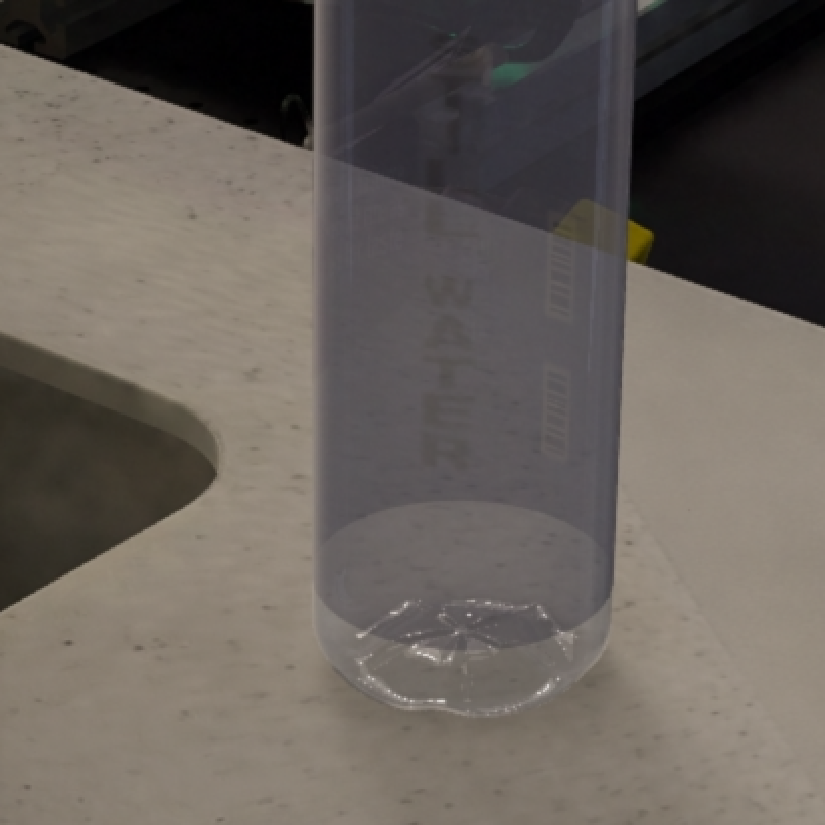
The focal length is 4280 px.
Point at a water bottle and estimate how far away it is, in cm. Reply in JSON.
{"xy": [421, 477], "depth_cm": 97.5}
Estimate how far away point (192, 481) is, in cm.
116.7
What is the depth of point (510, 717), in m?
1.017
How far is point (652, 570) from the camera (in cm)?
108.2
